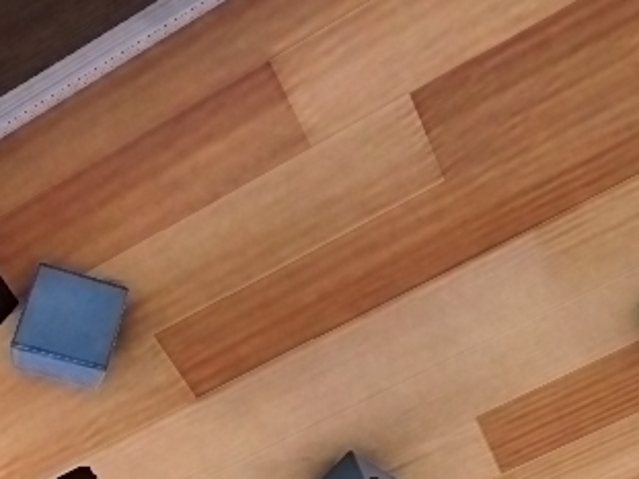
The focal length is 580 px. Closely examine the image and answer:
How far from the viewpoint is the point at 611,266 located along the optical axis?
21.6 cm

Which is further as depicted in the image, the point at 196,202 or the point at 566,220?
the point at 566,220

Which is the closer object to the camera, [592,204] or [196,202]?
[196,202]

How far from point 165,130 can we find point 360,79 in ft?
0.190

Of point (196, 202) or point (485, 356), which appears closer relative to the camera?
point (196, 202)

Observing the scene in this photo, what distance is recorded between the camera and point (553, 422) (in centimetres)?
23.4

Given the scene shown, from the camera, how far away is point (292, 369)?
201 millimetres

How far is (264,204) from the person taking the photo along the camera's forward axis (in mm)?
180

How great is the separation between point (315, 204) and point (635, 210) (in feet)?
0.342

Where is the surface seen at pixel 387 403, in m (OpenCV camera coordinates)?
(0.022, 0.060, 0.215)

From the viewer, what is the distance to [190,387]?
19.4 cm

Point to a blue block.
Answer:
(60, 336)

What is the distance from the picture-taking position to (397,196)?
0.621 ft

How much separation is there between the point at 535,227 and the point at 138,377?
139 mm

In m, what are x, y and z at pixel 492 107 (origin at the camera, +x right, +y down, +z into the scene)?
(0.048, -0.038, 0.187)

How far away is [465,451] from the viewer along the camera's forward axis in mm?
230

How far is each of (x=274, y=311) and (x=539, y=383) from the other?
0.102 metres

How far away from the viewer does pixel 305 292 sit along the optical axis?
19.3cm
